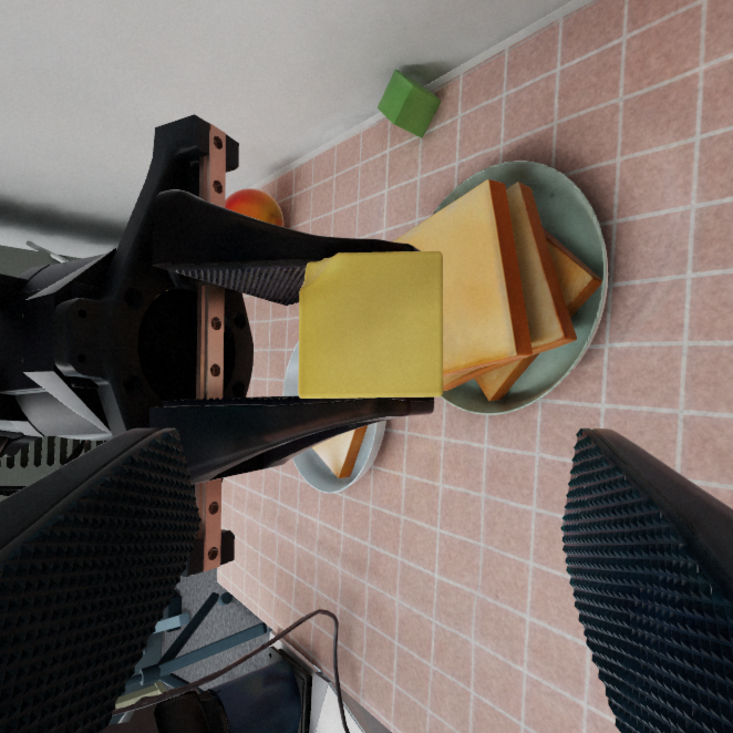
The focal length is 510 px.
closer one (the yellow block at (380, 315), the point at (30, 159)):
The yellow block at (380, 315).
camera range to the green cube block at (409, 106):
43.7 centimetres.
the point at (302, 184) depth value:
63.4 centimetres.
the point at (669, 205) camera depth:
28.8 centimetres.
